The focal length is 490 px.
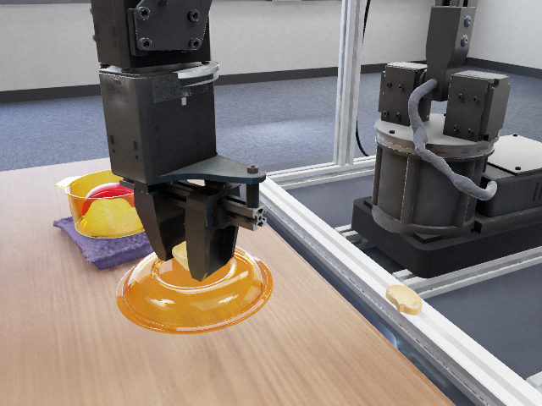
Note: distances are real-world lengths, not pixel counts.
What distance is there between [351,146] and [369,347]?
1.166 ft

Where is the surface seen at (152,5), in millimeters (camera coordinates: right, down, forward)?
(-47, -79, 196)

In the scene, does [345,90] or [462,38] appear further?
[345,90]

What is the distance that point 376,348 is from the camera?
1.067ft

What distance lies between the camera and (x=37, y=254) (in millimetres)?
436

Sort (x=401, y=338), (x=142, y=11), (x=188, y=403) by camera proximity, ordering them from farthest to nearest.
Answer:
(x=401, y=338), (x=188, y=403), (x=142, y=11)

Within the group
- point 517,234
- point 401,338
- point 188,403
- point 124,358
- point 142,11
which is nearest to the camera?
point 142,11

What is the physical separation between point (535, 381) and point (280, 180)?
37.2 cm

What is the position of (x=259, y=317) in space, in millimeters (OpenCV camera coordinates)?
(-8, 82, 354)

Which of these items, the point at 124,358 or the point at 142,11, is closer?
the point at 142,11

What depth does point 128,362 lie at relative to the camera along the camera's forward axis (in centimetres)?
31.2

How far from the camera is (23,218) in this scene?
1.646 ft

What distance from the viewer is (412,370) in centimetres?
30.6

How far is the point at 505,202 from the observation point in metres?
0.415

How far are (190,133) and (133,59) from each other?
43 mm

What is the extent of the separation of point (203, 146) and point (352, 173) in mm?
436

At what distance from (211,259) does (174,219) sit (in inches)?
1.18

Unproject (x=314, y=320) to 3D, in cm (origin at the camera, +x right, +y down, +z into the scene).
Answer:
(3.1, 8.4, 35.2)

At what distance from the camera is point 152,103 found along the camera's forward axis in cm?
20.9

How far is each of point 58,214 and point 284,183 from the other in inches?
10.35

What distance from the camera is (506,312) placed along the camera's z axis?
1.279 ft

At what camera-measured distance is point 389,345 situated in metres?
0.329

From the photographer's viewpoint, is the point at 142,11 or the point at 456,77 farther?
the point at 456,77
